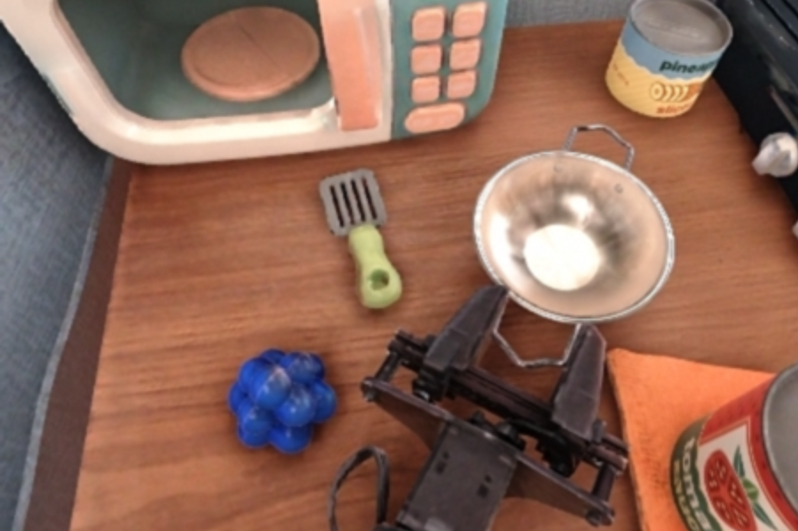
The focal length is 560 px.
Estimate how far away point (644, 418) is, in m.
0.260
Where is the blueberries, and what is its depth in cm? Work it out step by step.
Location: (264, 400)
Edges: (228, 400), (335, 400)
Span in pixels = 335 − 228 = 107 px
Real span ≈ 4.7 cm
Distance = focal length × real span ÷ span in pixels = 560 × 4.7 ÷ 107 = 24.6 cm
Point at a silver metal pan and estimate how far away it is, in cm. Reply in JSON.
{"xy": [565, 207], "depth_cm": 30.9}
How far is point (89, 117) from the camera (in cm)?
29.3
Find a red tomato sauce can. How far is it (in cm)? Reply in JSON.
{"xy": [795, 466], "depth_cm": 18.2}
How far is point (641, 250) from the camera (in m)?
0.284
